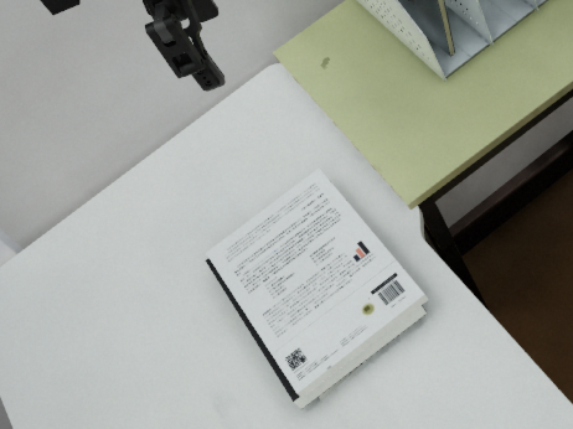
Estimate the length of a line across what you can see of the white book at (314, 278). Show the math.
Actual size ≈ 18.2 cm
Opposite edges: (253, 326), (373, 233)
Apparent size = √((373 - 253)² + (326 - 233)²) = 152 px
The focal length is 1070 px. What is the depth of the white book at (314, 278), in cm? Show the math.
Distance from the camera = focal length × actual size / apparent size = 1070 × 18.2 / 152 = 128.1 cm
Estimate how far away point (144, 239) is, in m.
1.50
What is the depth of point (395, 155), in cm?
141.2
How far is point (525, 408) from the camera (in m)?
1.15
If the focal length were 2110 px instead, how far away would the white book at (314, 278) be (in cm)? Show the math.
Distance from the camera = focal length × actual size / apparent size = 2110 × 18.2 / 152 = 252.6 cm
